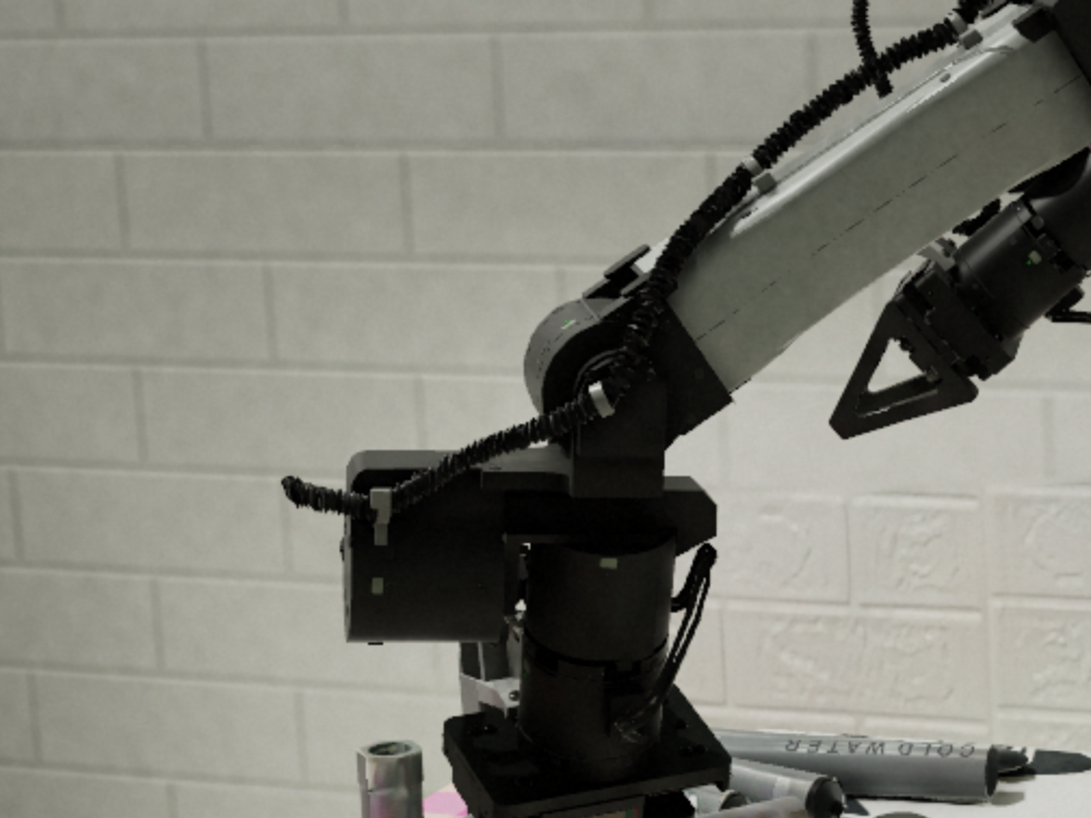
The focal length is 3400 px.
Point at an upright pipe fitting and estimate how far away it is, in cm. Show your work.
Pixel: (397, 777)
Edges: (361, 805), (423, 803)
Apparent size = √((423 − 361)² + (805 − 803)²) = 62 px
Real size ≈ 3.2 cm
Distance = focal length × real size / apparent size = 3400 × 3.2 / 62 = 175.5 cm
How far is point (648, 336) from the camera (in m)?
1.252
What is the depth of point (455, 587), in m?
1.282
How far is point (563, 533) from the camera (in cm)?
128.8
